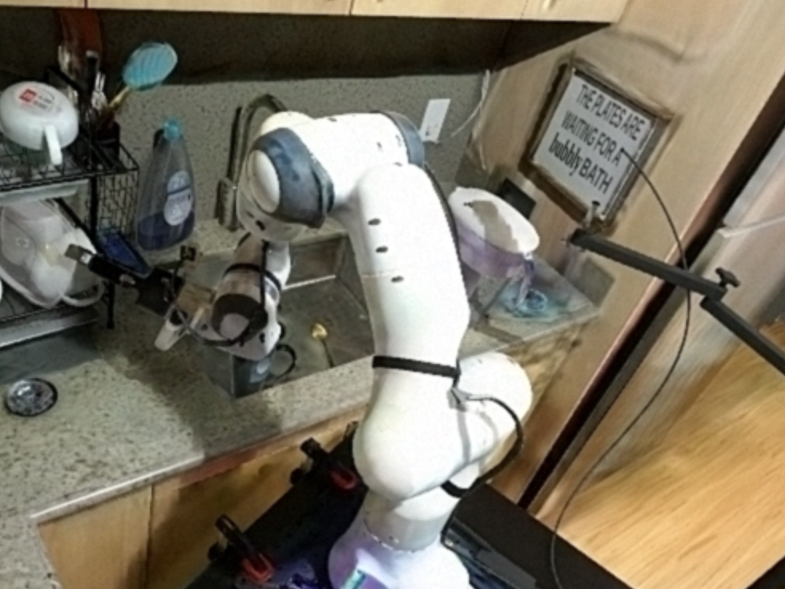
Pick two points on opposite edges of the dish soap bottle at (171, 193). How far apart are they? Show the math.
Real span ≈ 11.3 cm
Edges: (142, 190), (196, 196)
Span in pixels = √((196 − 142)² + (196 − 190)²) = 54 px
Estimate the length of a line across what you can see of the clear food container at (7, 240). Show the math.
Real span ≈ 13.8 cm
Edges: (0, 276), (54, 209)
Span in pixels = √((54 − 0)² + (276 − 209)²) = 86 px
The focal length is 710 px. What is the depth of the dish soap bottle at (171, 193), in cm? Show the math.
Depth = focal length × real span ÷ span in pixels = 710 × 11.3 ÷ 54 = 148.6 cm
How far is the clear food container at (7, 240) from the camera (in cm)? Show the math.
Depth = focal length × real span ÷ span in pixels = 710 × 13.8 ÷ 86 = 113.9 cm
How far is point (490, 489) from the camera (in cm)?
126.3
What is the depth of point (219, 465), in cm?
122.8
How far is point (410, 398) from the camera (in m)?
0.74
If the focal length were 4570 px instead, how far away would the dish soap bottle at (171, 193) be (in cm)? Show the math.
Depth = focal length × real span ÷ span in pixels = 4570 × 11.3 ÷ 54 = 956.3 cm
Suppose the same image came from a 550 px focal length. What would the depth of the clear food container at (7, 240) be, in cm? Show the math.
Depth = focal length × real span ÷ span in pixels = 550 × 13.8 ÷ 86 = 88.3 cm
